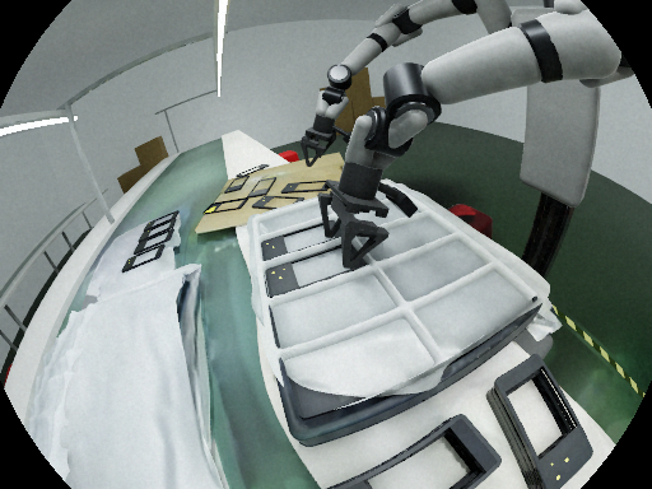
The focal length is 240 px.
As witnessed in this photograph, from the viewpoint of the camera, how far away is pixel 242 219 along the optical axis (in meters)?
0.680

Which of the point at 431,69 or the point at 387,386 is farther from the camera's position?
the point at 387,386

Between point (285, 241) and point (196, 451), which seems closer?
point (196, 451)

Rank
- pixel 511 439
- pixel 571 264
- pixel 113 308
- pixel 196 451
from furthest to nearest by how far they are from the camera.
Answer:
pixel 571 264 → pixel 113 308 → pixel 196 451 → pixel 511 439

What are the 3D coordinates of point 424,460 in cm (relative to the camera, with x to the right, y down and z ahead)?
(10.5, 22.9, 17.1)

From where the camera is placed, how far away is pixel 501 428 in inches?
6.66

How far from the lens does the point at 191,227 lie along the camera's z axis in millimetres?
797

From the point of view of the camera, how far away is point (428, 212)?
47.4cm

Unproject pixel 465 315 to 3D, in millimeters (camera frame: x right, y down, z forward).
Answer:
(186, 94, 278)

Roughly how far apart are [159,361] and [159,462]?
15.6 centimetres

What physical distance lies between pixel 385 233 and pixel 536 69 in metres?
0.268

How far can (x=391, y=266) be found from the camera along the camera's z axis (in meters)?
0.381

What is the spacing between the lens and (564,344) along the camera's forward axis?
725mm

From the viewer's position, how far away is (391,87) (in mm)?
218

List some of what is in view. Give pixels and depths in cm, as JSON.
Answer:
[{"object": "brown cardboard sheet", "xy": [326, 166], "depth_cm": 94.9}, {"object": "white sheet", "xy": [73, 329], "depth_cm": 34.8}, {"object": "white compartment tray", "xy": [317, 434], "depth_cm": 18.7}]

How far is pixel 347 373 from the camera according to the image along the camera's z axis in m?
0.250

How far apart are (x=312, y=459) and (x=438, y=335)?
8.27 inches

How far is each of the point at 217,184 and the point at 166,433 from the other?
3.935 ft
